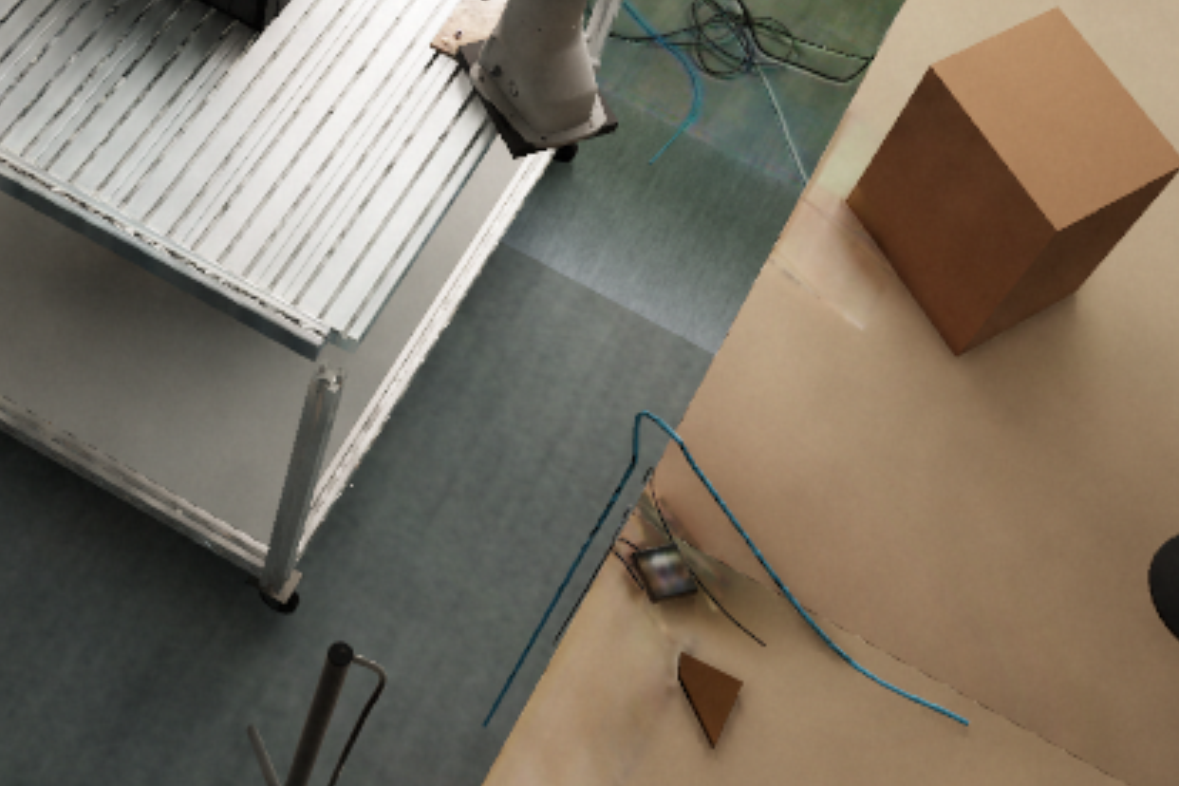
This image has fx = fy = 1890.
So how far away from us is the big carton in this picture (meters)? 2.68 m.
What is the width of the big carton (meters)? 0.41 m.
How far is the big carton at (946, 180) away from the small dark square electronics at (656, 570) (meters)? 0.71 m.
